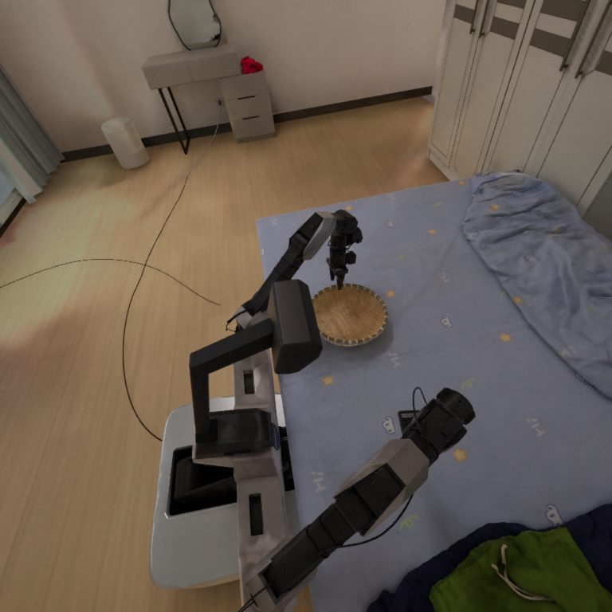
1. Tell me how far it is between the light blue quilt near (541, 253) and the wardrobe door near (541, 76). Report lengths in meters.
0.93
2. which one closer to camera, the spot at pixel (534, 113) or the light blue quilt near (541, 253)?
light blue quilt near (541, 253)
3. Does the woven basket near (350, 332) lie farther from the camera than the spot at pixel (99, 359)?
Nope.
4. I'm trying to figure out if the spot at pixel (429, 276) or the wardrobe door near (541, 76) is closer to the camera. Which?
spot at pixel (429, 276)
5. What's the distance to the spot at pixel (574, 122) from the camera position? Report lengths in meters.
1.45
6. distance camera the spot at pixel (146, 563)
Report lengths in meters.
1.19
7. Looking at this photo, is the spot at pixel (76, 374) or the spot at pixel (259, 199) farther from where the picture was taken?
spot at pixel (259, 199)
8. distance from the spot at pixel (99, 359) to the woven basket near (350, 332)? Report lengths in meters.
1.46
